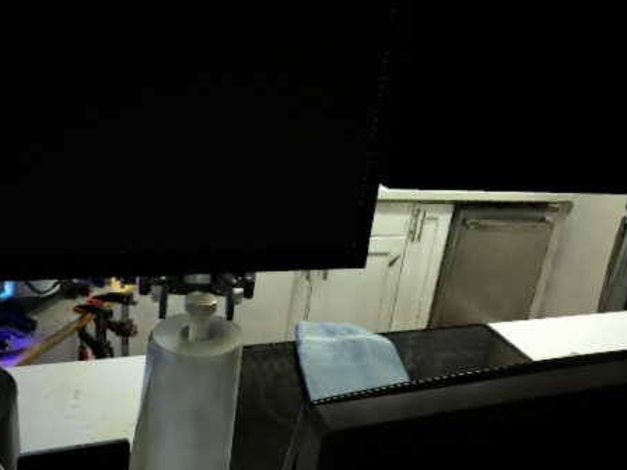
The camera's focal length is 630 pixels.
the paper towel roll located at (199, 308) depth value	69.9 centimetres
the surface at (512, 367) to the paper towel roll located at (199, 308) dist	39.4 centimetres
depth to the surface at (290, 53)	43.0 centimetres
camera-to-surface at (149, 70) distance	40.0 centimetres
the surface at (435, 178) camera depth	51.8 centimetres
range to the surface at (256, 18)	41.3 centimetres
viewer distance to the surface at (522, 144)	54.0 centimetres
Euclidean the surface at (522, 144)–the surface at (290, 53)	23.0 centimetres
